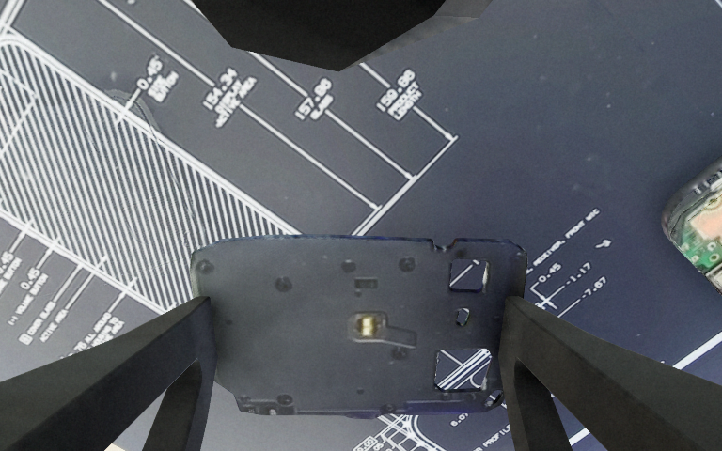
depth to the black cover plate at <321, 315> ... 13 centimetres
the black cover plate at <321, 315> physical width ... 6 centimetres
